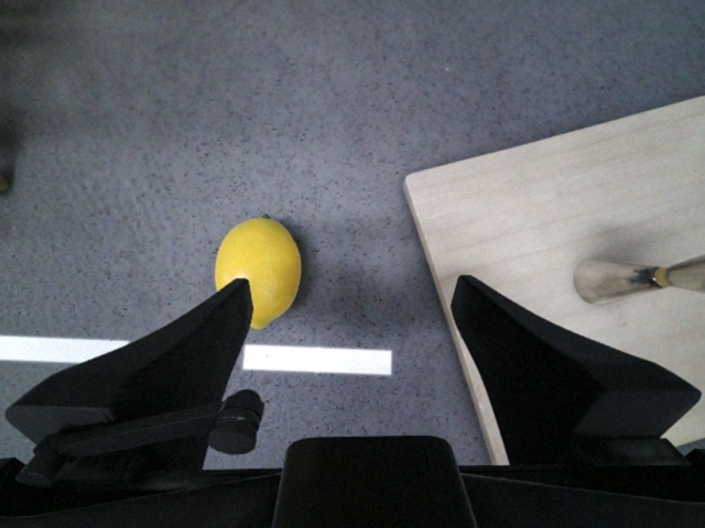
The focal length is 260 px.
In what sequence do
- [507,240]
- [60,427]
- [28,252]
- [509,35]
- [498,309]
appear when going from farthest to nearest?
[509,35] → [28,252] → [507,240] → [498,309] → [60,427]

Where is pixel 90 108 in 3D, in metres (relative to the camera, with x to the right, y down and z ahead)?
(-0.271, -0.161, 0.268)

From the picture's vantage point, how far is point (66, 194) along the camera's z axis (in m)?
0.256

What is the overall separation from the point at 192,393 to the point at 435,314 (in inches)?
7.96

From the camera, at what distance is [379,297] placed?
240 millimetres

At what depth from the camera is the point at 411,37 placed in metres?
0.278

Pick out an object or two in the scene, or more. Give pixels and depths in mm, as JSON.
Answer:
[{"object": "silver metal jigger", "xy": [587, 279], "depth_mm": 211}]

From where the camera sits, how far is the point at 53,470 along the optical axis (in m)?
0.050

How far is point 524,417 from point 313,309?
18.3 centimetres

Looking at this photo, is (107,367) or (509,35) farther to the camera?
(509,35)

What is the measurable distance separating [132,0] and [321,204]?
1.038 feet

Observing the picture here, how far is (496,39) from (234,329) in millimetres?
376

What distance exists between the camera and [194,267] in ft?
0.803

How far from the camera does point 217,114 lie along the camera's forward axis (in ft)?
0.874

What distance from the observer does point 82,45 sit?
27.9 cm

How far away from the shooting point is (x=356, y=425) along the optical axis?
22.5 centimetres

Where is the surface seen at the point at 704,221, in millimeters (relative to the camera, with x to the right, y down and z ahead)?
(310, -37, 228)

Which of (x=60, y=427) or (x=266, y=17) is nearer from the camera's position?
(x=60, y=427)
